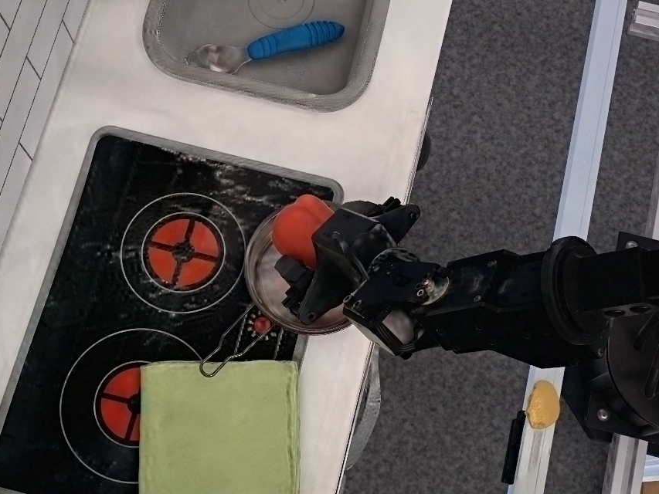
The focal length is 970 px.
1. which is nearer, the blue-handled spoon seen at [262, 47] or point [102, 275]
point [102, 275]
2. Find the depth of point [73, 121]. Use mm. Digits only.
735
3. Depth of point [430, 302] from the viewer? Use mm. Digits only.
479
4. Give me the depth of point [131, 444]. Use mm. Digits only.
669
